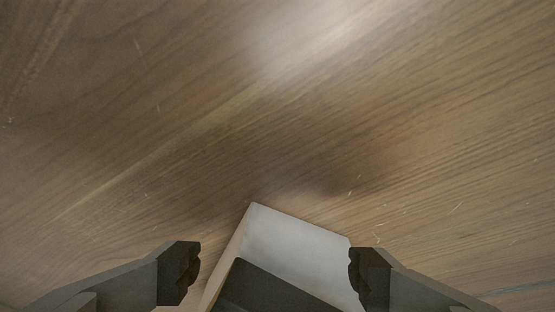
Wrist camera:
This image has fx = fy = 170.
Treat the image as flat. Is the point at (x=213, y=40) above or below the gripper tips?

The point at (x=213, y=40) appears above the gripper tips in the image.

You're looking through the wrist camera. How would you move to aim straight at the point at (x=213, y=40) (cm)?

The move is 3.6 centimetres to the left and 11.7 centimetres up.

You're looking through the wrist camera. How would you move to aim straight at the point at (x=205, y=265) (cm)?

The move is 8.9 centimetres to the left and 8.7 centimetres down.

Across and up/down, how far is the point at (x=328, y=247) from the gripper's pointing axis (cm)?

Aligning the claw with the point at (x=328, y=247) in the gripper's own frame takes 4.6 centimetres to the right and 3.2 centimetres down.

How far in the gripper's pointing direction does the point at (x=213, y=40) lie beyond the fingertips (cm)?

1.5 centimetres.

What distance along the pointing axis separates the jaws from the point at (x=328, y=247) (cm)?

About 6.7 centimetres, forward only.

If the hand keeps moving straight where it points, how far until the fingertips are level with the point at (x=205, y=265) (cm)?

12.4 centimetres along the approach axis.

